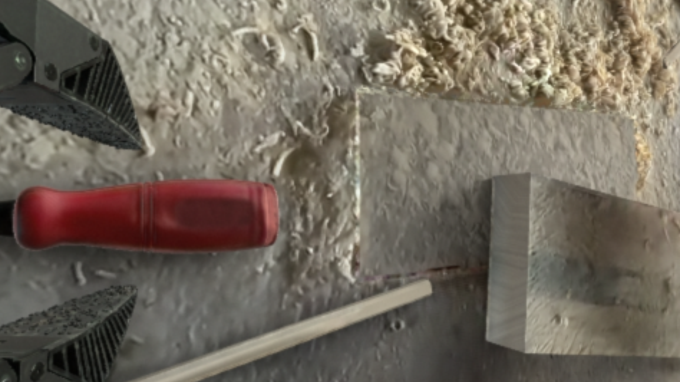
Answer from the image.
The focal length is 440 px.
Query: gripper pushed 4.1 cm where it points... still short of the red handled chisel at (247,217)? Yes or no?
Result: no
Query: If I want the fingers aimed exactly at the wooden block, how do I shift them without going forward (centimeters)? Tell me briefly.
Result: Roughly 30.6 cm to the right and 4.0 cm down.
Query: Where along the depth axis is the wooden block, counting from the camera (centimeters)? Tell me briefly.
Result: Somewhere near 33.4 cm.
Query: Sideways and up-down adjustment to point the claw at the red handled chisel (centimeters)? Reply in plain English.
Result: 4.6 cm to the right and 0.1 cm down in the end effector's frame.
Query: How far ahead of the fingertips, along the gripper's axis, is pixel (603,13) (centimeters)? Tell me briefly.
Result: 22.0 cm ahead.
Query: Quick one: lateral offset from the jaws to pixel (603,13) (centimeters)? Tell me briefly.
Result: Estimate: 33.3 cm to the right.
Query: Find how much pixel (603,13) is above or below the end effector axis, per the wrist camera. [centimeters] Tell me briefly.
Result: 18.5 cm up.
